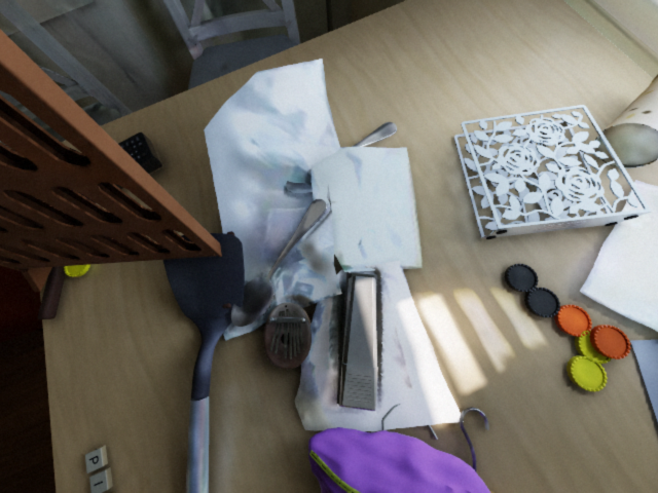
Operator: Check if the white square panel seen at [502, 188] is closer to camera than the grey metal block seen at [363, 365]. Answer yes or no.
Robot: No.
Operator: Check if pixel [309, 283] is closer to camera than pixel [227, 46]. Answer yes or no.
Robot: Yes.
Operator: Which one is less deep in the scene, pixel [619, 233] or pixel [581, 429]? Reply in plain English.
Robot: That would be pixel [581, 429].
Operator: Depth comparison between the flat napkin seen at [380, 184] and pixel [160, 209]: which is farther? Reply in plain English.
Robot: That's the flat napkin seen at [380, 184].
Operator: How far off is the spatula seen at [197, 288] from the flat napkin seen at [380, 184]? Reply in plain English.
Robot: Close to 0.260 m.
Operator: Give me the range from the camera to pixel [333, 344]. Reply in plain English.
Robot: Around 0.268 m.
